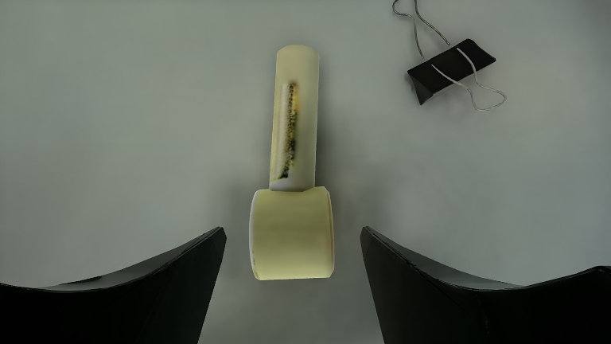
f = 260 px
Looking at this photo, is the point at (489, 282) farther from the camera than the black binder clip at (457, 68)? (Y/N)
N

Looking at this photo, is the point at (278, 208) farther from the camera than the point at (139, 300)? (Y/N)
Y

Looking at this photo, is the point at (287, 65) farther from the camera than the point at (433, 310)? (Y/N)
Y

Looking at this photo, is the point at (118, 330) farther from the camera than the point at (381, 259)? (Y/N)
N

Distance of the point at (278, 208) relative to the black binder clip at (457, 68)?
Approx. 158 millimeters

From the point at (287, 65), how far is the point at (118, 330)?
Approx. 158 millimeters

